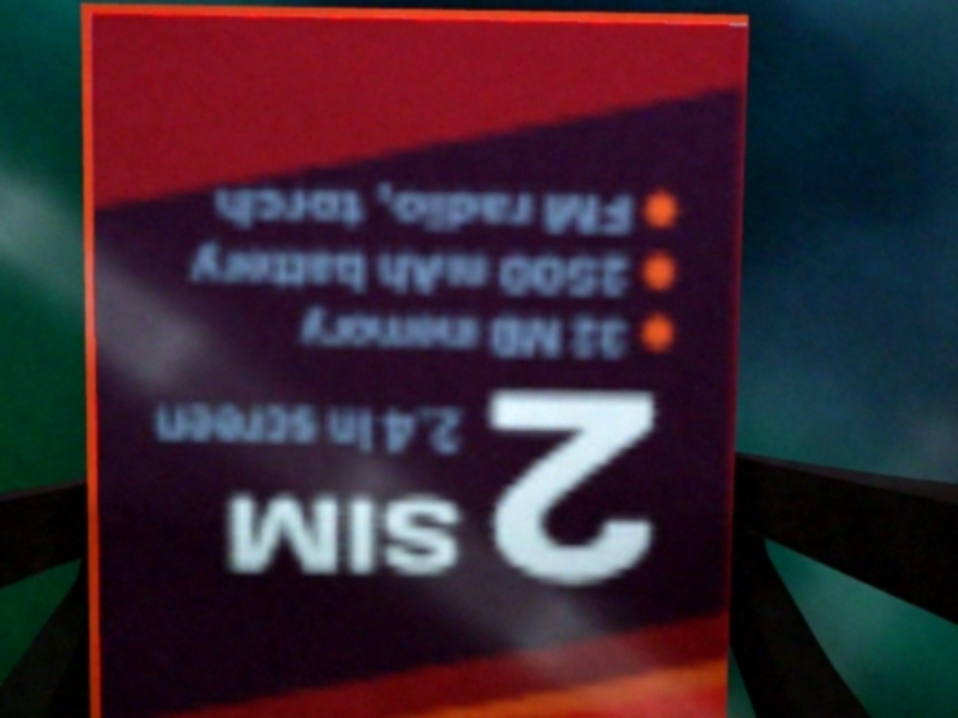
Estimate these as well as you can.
- lens-to-spot at (840, 605) distance: 13.6 centimetres.
- the spot at (765, 33) from fingertips, gripper axes: Right by 6.6 centimetres, up by 7.7 centimetres, forward by 4.8 centimetres.
- L/R offset from the gripper to the spot at (891, 151): Right by 9.2 centimetres.
- the spot at (891, 151) up/down from approach axis (gripper frame): Up by 5.4 centimetres.
- the spot at (840, 605) alignment move from the gripper's centerline: Right by 8.4 centimetres, down by 3.6 centimetres.
- approach-axis distance from the jaw tips to the spot at (891, 151): 4.2 centimetres.
